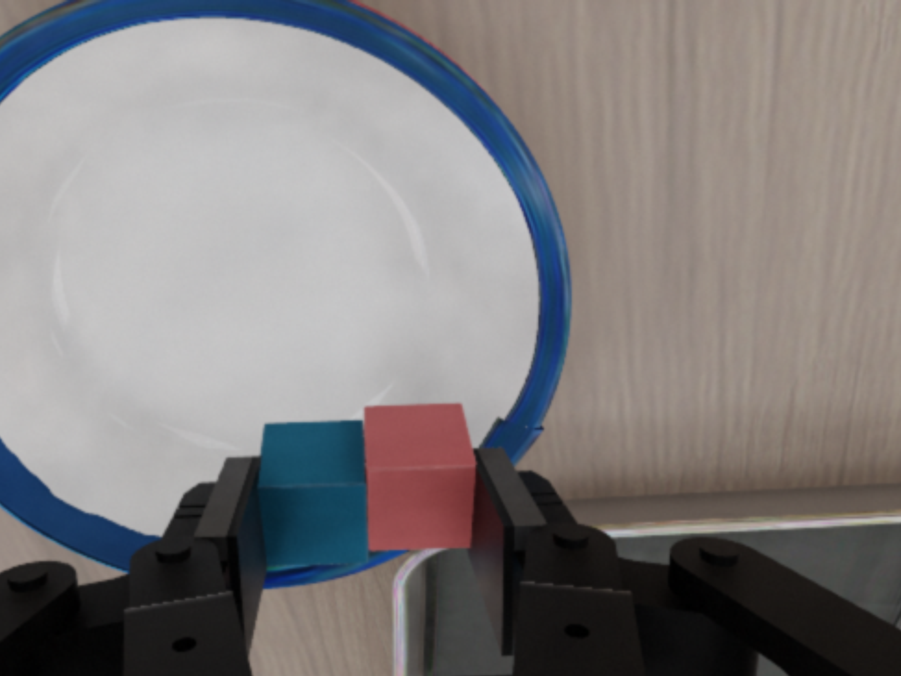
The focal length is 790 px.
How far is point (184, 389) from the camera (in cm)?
20.8
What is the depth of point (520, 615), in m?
0.083
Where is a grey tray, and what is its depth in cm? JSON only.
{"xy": [739, 502], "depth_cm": 23.7}
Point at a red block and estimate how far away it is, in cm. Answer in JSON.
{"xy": [413, 456], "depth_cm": 14.4}
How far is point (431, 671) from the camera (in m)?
0.285
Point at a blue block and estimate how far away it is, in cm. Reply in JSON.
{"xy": [298, 510], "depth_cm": 14.6}
